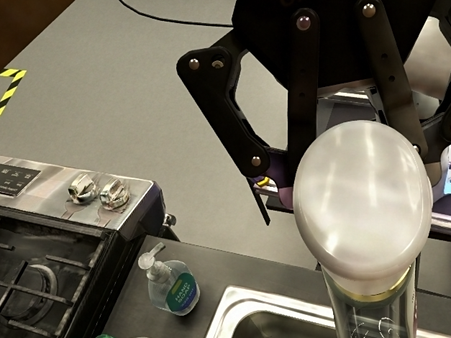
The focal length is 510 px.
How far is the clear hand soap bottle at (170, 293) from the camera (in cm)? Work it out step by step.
Real size: about 7.6 cm
Opposite edges: (159, 308), (189, 271)
Size in the image = sqrt((189 - 159)^2 + (308 - 271)^2) = 48 px
Depth = focal length * real size / size in the image = 510 * 7.6 / 48 = 80.8 cm
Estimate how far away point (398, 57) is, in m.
0.199
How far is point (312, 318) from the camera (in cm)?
81.3
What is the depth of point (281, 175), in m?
0.222
